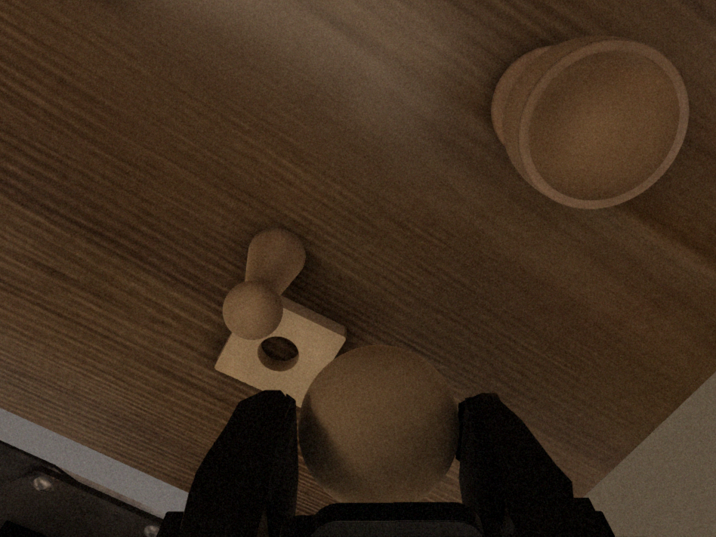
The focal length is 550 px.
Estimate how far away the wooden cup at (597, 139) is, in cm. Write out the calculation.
True size ≈ 4.9 cm
Endpoints: (571, 39), (615, 205)
Apparent size = √((615 − 571)² + (205 − 39)²) = 172 px
Depth = focal length × true size ÷ apparent size = 550 × 4.9 ÷ 172 = 15.7 cm
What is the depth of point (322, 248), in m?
0.231
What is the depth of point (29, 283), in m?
0.240
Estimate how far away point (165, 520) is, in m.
0.104
